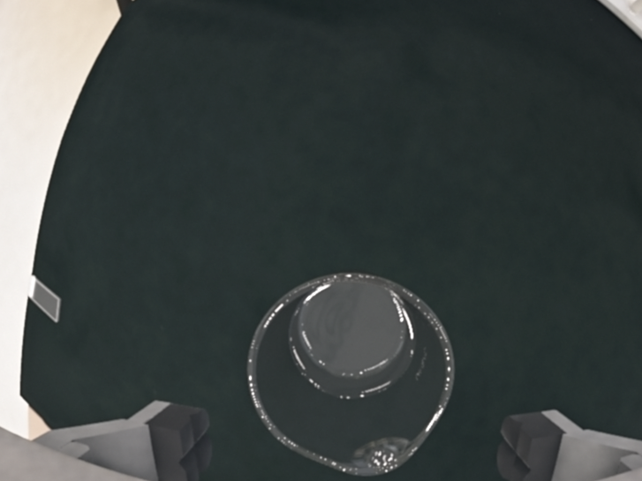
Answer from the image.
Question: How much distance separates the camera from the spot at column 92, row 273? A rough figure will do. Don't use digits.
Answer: twenty-three centimetres

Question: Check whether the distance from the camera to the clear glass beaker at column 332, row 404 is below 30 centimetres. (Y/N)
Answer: Y

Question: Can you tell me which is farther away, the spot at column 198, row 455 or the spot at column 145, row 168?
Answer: the spot at column 145, row 168

